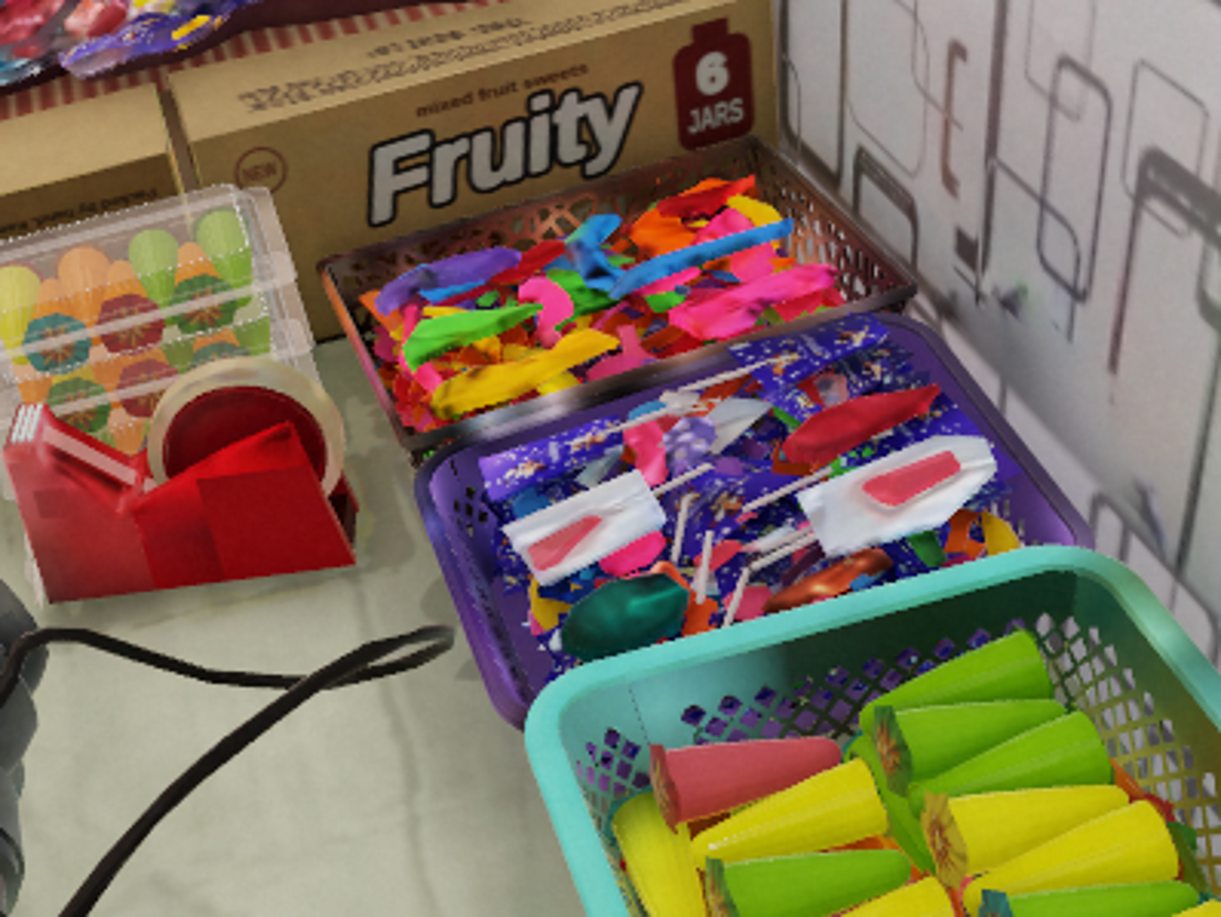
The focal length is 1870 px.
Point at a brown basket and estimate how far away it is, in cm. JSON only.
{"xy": [630, 182], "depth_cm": 103.0}
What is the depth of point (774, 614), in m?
0.71
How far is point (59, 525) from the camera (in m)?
0.90
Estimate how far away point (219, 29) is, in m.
1.05
